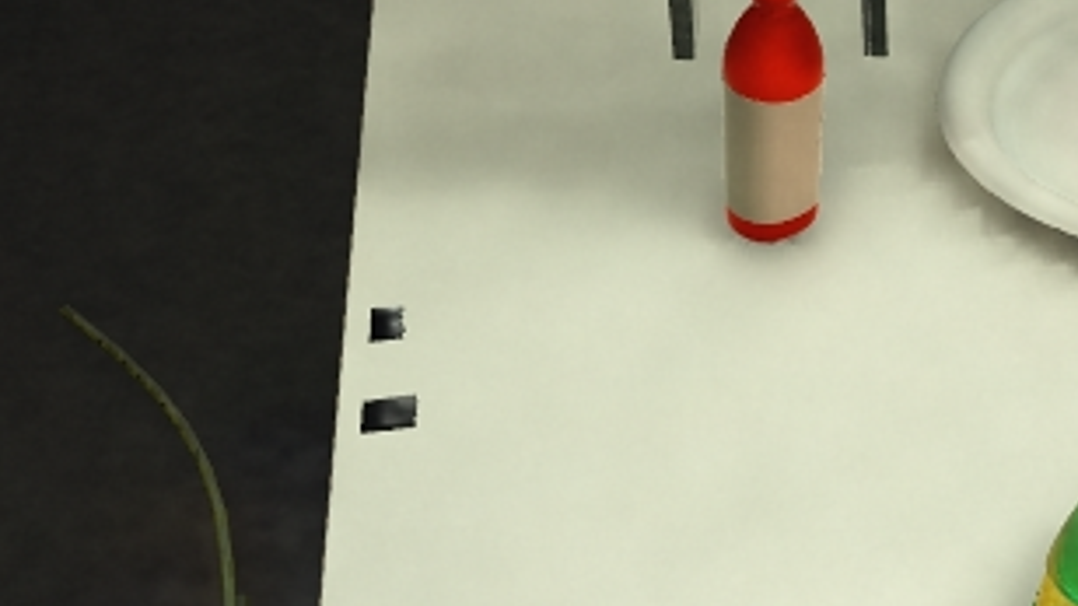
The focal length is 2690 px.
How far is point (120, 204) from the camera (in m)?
2.149
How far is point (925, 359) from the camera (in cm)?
84.7
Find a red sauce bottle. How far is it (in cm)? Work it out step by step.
Pixel: (775, 40)
Opposite edges: (721, 108), (821, 108)
Size in pixels = 821 - 721 = 100 px
Real size: about 3.2 cm
Distance from the camera = focal length * real size / size in pixels = 2690 * 3.2 / 100 = 86.1 cm
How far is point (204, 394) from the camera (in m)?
1.992
